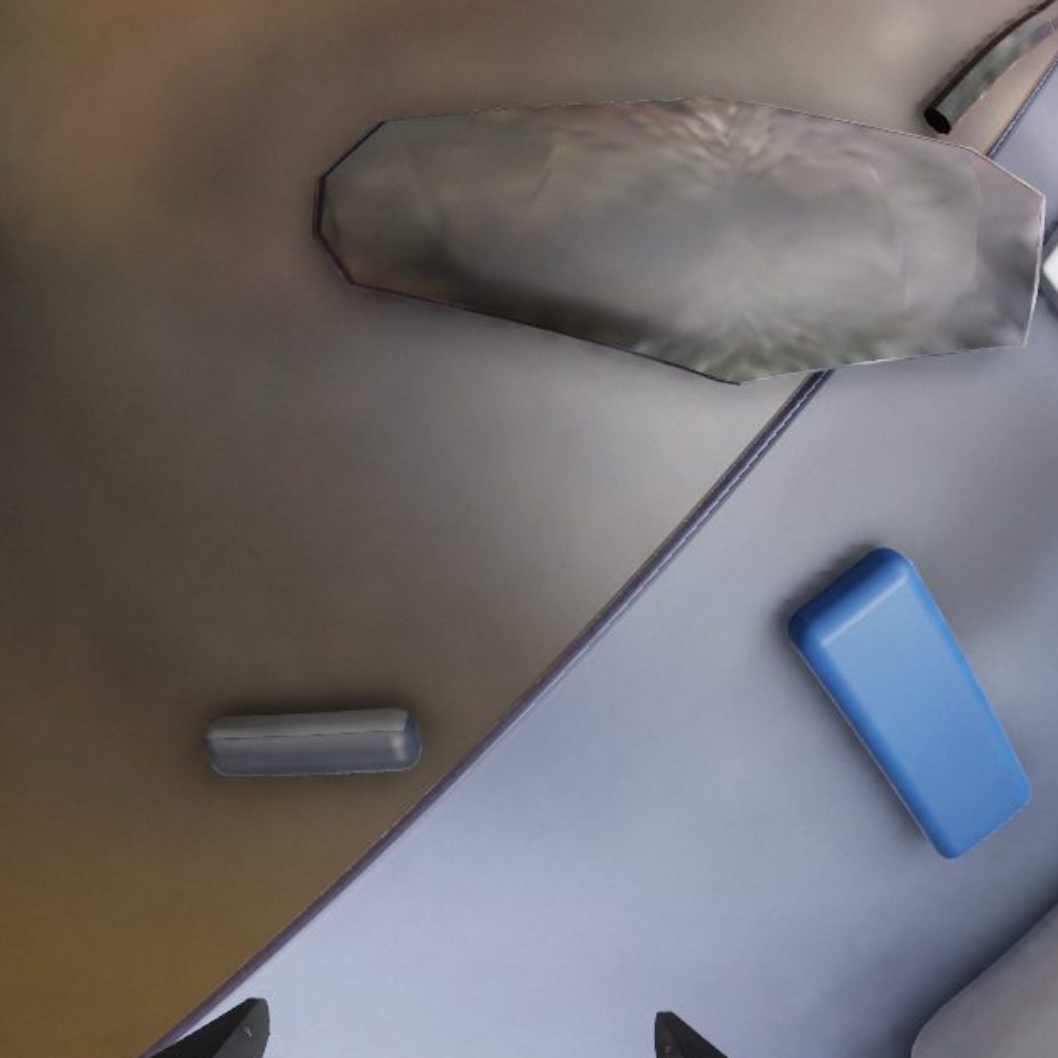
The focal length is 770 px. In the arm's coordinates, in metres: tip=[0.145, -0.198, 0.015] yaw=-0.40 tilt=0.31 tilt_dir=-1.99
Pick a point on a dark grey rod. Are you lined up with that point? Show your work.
Dark grey rod: at (321, 746)
Going straight down, the gripper lands at: (476, 837)
Gap right in the image ≈ -0.024 m
Gap up in the image ≈ 0.025 m
Image right, in the arm's axes = (cos(yaw), sin(yaw)) = (cos(-0.40), sin(-0.40)) = (0.921, -0.389)
Image up, in the arm's axes = (-sin(yaw), cos(yaw)) = (0.389, 0.921)
Move = gap right × image right + gap up × image up = -0.024 × (0.921, -0.389) + 0.025 × (0.389, 0.921) = (-0.012, 0.032) m
New position = tip + move = (0.145, -0.198) + (-0.012, 0.032) = (0.133, -0.166) m
Distance to move = √((-0.012)² + 0.032²) = 0.034 m
Lined up (within 0.02 m)? 0.034 ≥ 0.02, so no
